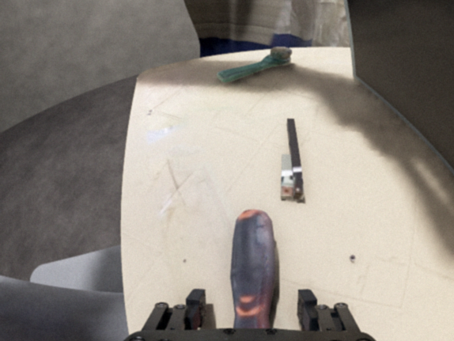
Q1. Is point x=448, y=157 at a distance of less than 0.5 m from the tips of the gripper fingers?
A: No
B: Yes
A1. B

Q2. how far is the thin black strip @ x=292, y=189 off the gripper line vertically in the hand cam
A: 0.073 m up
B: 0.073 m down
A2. A

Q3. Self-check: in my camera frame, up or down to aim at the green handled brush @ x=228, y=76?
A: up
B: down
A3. A

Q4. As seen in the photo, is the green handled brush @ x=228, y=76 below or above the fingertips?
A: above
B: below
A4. A

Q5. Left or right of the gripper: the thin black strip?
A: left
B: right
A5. B

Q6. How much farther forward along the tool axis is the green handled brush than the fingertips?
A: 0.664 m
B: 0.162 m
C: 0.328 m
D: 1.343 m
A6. B

